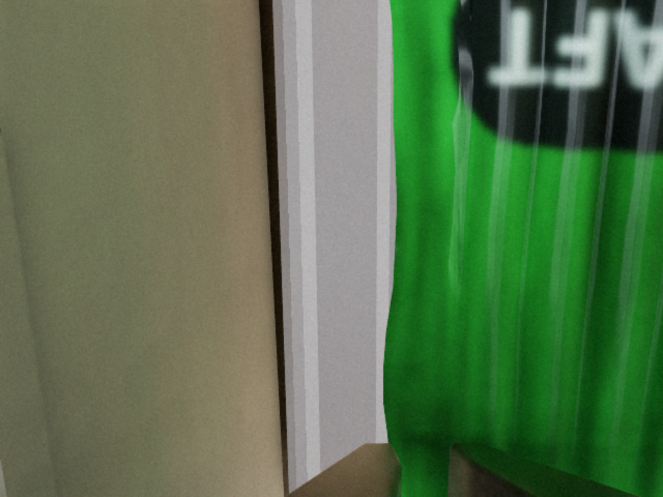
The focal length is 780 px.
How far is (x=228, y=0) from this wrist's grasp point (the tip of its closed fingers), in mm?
71

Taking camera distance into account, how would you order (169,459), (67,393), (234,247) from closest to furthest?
(67,393) → (169,459) → (234,247)

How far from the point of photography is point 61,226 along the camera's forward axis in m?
0.066

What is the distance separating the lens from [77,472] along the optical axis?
2.73 inches

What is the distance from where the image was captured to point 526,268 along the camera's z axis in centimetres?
10.1

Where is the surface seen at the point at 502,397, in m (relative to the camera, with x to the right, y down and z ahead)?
(0.023, 0.020, 0.106)

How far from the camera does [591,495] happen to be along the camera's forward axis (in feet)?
0.239

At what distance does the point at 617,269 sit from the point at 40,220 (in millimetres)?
69

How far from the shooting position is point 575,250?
98 mm

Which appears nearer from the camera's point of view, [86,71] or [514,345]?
[86,71]

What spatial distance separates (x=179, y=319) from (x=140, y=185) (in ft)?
0.065

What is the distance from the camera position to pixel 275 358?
0.145 metres

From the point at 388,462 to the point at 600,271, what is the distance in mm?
36

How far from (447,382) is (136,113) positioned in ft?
0.188

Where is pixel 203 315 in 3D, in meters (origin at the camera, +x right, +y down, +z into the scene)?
(-0.017, 0.009, 0.103)

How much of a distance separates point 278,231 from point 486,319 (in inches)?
1.90

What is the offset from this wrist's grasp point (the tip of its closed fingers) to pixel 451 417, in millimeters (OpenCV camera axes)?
(5, -6, 4)

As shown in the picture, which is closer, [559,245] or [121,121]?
[121,121]

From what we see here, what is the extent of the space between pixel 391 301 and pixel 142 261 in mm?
41

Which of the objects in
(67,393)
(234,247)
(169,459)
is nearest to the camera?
(67,393)

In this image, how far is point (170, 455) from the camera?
0.092 m

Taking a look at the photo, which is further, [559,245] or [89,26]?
[559,245]

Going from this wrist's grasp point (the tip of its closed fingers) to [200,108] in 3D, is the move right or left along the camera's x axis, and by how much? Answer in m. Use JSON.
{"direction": "left", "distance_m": 0.029}

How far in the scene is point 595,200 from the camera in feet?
0.318

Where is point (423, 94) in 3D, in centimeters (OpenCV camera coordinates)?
(1.2, -2.0, 10.1)

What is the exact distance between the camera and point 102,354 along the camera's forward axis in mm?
74
